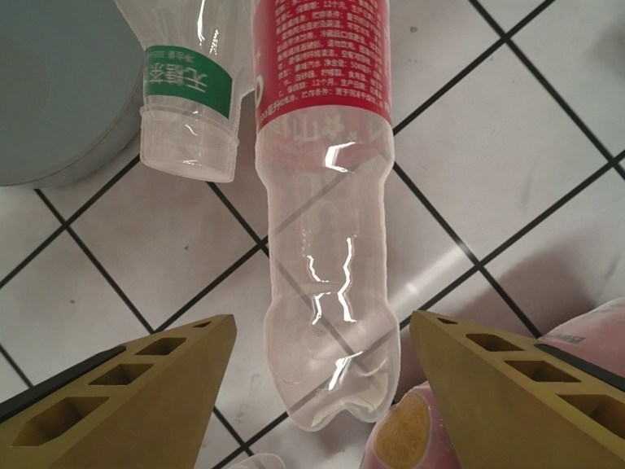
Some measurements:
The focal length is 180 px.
[request] Find the real distance, not the image one, between the clear plastic bottle at (348,168) and the point at (550,444).
Options: 13.4 cm | 7.6 cm
[reply] 7.6 cm
[request] For this image, is the camera closer to the point at (552,341) or not, when compared with the clear plastic bottle at (348,168)?
Options: Yes | No
[reply] No
[request] Camera-wise, the point at (259,422) or the point at (550,444), which is closer?
Options: the point at (550,444) | the point at (259,422)
[reply] the point at (550,444)
[request] For this image, determine the depth of the point at (39,329).
Options: 13.3 cm | 7.6 cm
[reply] 13.3 cm
[request] Check whether the point at (133,394) lies at a greater depth than the point at (599,191).
Options: Yes | No
[reply] No
[request] the depth at the point at (602,153)?
Options: 17.5 cm | 4.5 cm | 11.1 cm | 7.1 cm
[reply] 11.1 cm
[request] How far from the point at (133,394) is the point at (599,191)?
Options: 14.2 cm | 23.5 cm
[reply] 23.5 cm
